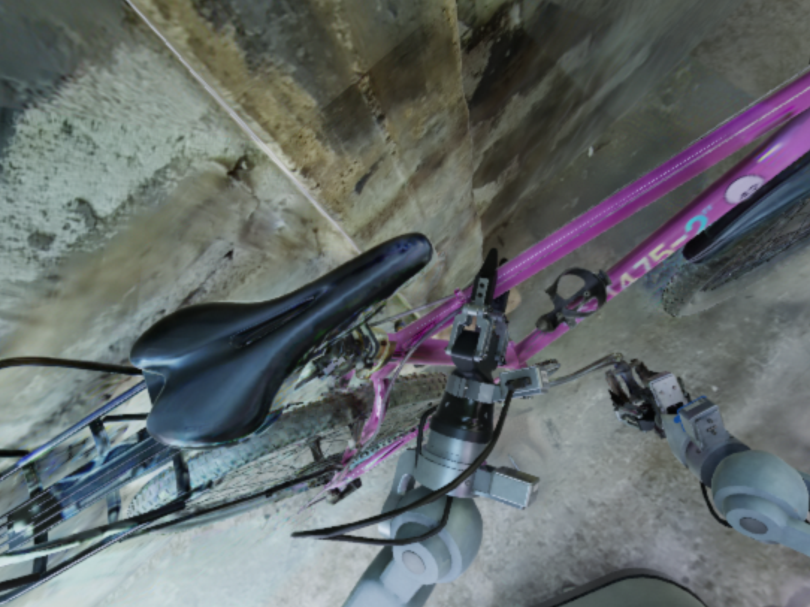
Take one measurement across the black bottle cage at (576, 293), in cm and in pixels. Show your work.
Actual size ≈ 13.9 cm
Endpoints: (535, 323), (605, 273)
Size in pixels = √((605 − 535)² + (323 − 273)²) = 86 px
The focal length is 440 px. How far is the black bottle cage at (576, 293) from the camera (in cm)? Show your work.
Distance = focal length × actual size / size in pixels = 440 × 13.9 / 86 = 71.1 cm
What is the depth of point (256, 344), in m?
0.349
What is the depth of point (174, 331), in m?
0.364
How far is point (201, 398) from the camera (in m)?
0.343
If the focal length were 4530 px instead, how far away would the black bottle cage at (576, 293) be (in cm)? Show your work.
Distance = focal length × actual size / size in pixels = 4530 × 13.9 / 86 = 732.2 cm
